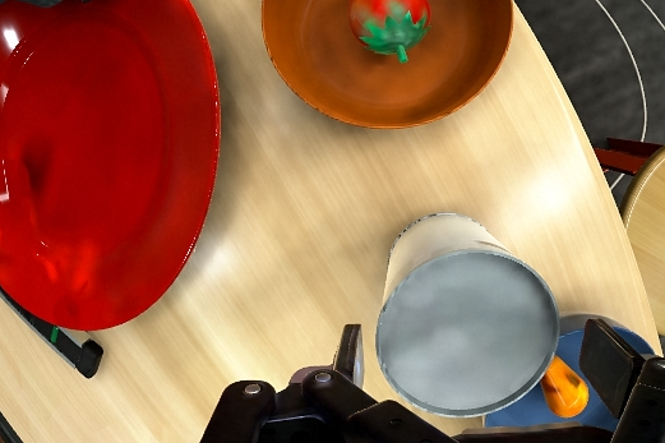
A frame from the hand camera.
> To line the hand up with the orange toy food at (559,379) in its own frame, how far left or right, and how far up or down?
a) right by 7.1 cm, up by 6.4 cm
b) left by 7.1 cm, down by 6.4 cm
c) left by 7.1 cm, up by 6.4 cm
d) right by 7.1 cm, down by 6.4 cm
d)
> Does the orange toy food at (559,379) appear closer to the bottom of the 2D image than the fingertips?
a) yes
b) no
a)
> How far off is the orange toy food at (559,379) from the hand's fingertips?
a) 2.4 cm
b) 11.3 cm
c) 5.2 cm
b)
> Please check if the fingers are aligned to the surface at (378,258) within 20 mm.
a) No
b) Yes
a)
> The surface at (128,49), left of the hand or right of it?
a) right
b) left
b)
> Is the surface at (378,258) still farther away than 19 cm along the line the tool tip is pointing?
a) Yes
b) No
b)
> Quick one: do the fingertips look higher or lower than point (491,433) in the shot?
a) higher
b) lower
a)
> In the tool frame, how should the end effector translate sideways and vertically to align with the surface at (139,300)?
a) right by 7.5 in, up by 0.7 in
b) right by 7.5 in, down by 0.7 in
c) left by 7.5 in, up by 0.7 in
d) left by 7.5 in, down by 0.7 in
d)
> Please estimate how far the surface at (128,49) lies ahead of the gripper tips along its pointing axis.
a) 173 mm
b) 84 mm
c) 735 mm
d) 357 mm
b)
